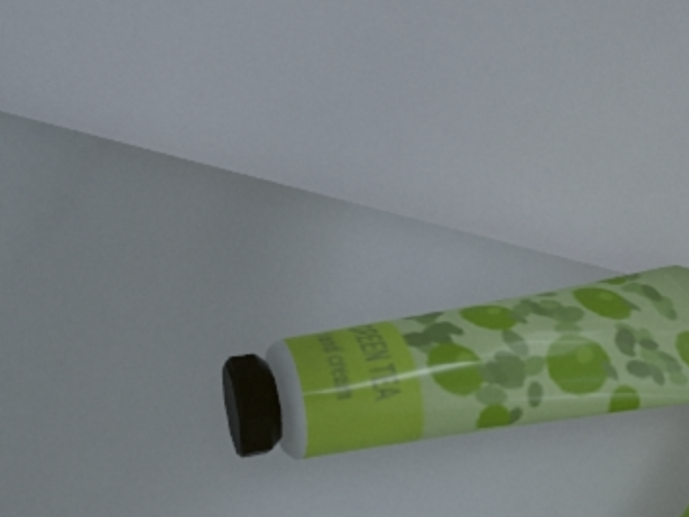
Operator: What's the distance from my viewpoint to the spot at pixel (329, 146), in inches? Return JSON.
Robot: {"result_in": 7.6}
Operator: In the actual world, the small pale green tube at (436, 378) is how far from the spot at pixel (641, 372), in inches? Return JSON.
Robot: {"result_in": 1.8}
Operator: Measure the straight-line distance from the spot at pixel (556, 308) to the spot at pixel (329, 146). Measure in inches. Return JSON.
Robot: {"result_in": 2.7}
